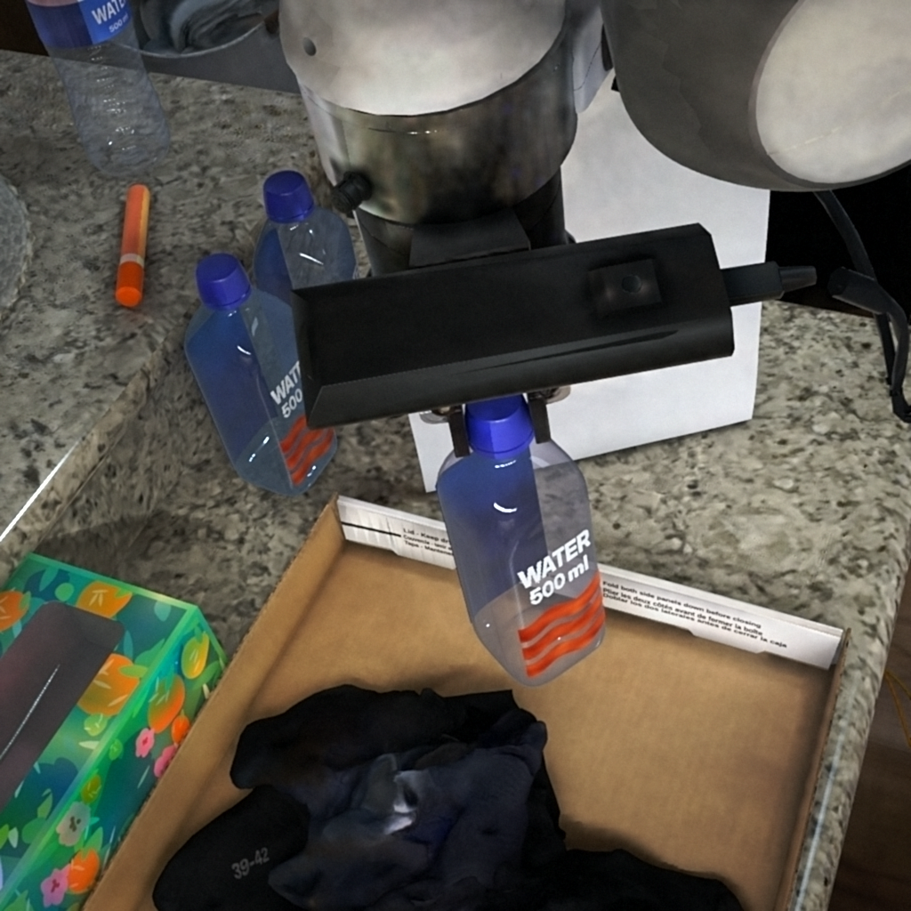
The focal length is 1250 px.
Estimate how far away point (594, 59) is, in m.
0.406
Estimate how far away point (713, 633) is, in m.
0.734
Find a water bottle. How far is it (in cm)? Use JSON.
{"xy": [517, 504], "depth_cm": 56.4}
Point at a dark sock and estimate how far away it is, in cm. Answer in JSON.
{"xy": [375, 836], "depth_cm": 61.5}
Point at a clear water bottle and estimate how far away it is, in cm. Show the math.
Pixel: (108, 116)
Opposite edges: (66, 92), (143, 62)
Size in pixels = sqrt((143 - 66)^2 + (92 - 62)^2) = 83 px
Actual size: about 5.7 cm
Distance = focal length * actual size / size in pixels = 1250 * 5.7 / 83 = 85.8 cm
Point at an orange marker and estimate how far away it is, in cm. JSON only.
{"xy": [133, 208], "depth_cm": 87.2}
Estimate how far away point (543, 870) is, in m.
0.620
